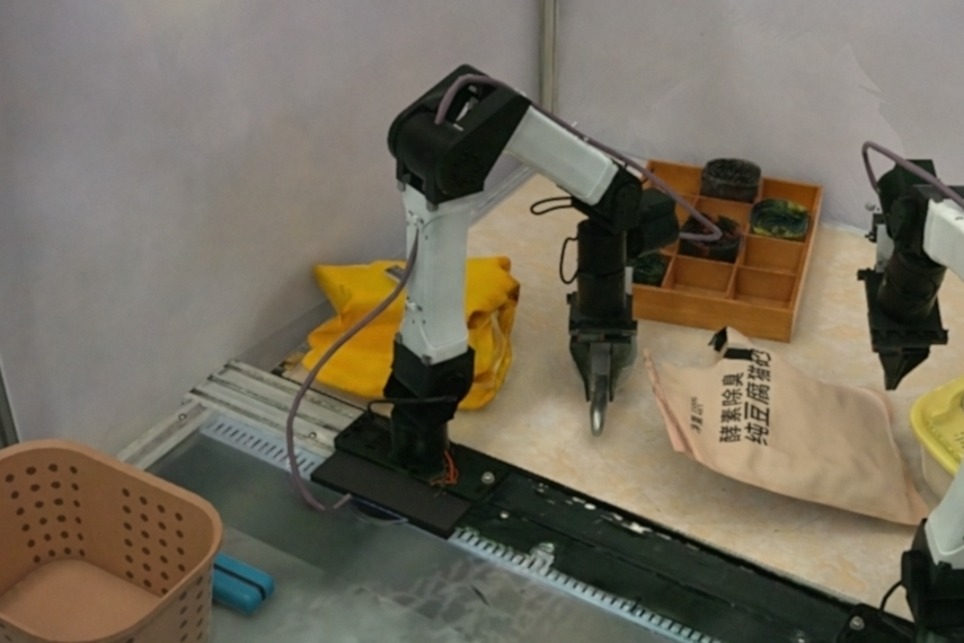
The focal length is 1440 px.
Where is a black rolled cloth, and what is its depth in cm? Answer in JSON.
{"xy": [726, 170], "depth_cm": 210.0}
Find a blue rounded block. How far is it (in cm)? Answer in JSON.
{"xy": [244, 596], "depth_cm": 143.1}
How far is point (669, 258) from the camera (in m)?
1.951
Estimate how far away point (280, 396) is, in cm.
172.3
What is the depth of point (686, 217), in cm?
210.8
